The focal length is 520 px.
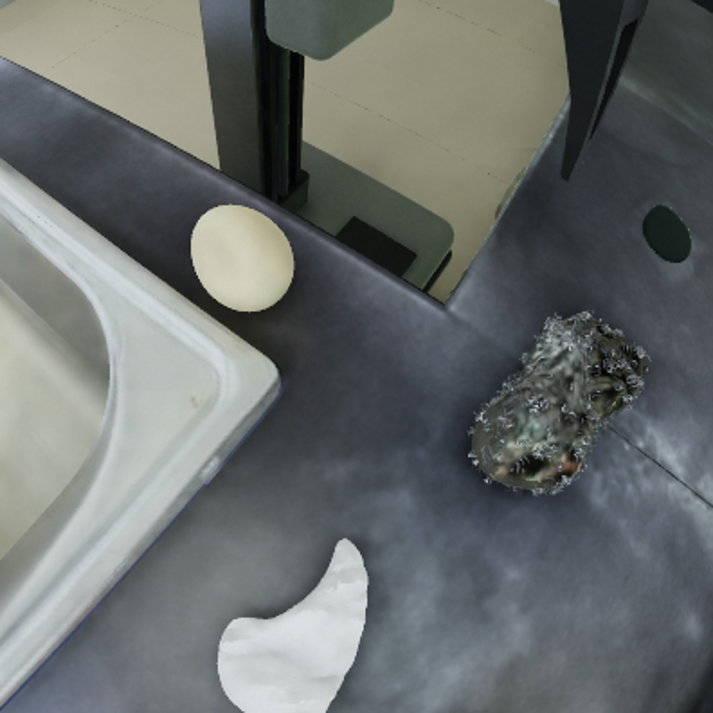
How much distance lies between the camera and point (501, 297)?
0.27 metres

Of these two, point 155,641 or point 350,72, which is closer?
point 155,641

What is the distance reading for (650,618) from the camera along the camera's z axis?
0.21 metres

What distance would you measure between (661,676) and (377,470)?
0.18 meters

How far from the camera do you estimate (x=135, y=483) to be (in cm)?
20.1

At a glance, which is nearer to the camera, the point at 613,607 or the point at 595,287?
the point at 613,607

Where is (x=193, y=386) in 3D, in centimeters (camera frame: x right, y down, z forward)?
(-7.2, 1.4, 22.2)

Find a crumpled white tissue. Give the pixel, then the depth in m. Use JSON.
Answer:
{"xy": [301, 679], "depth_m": 0.167}

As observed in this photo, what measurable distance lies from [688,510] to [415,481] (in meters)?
0.15

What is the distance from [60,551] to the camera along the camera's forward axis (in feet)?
0.60

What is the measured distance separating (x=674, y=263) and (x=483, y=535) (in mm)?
218

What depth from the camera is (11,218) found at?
24.4 cm

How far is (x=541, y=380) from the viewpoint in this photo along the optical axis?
0.22 metres

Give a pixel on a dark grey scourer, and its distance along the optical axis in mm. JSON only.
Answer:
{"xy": [578, 377], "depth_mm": 222}

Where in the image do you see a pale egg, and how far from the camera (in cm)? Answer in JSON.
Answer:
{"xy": [245, 240], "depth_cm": 20.8}

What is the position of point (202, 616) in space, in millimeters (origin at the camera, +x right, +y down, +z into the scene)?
(-58, 107, 187)

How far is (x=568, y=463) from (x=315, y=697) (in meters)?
0.13

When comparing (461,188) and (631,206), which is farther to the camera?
(461,188)

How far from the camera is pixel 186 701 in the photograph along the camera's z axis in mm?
171

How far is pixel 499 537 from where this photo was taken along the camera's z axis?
21.6cm
